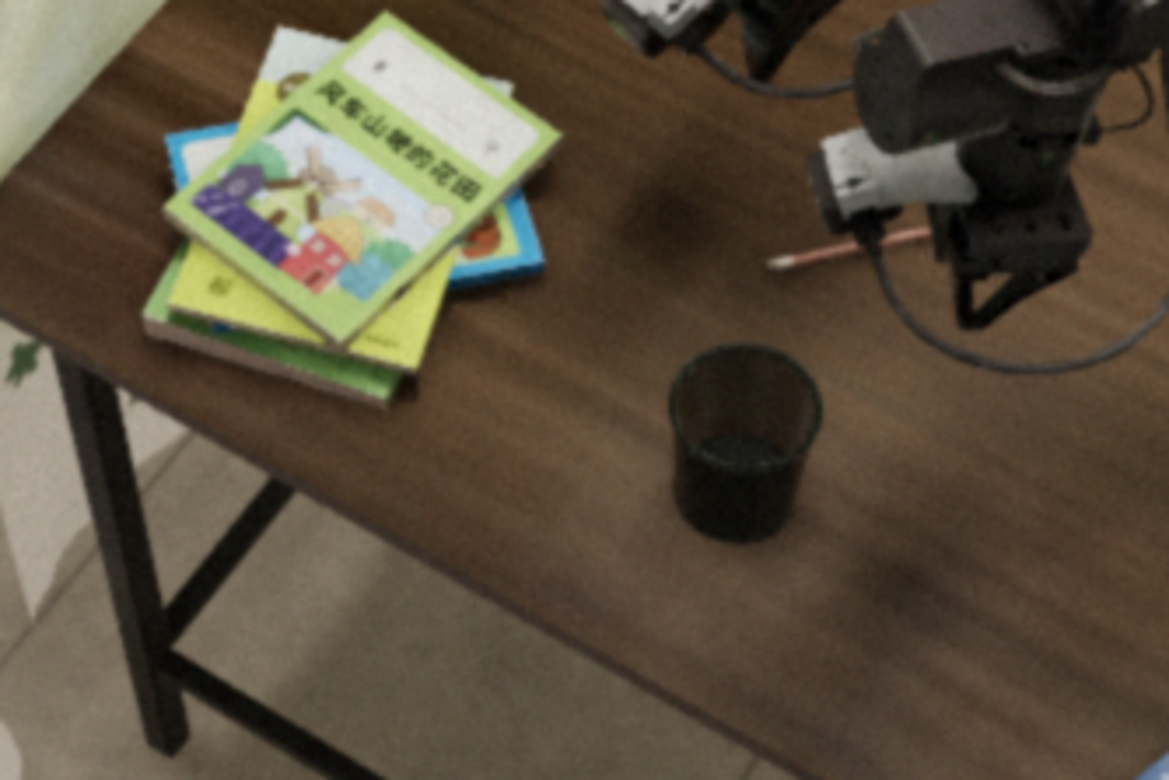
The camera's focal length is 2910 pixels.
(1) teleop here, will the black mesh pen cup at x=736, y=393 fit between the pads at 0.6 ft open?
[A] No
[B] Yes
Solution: [B] Yes
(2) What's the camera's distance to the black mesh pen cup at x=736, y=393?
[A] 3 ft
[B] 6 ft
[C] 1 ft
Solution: [B] 6 ft
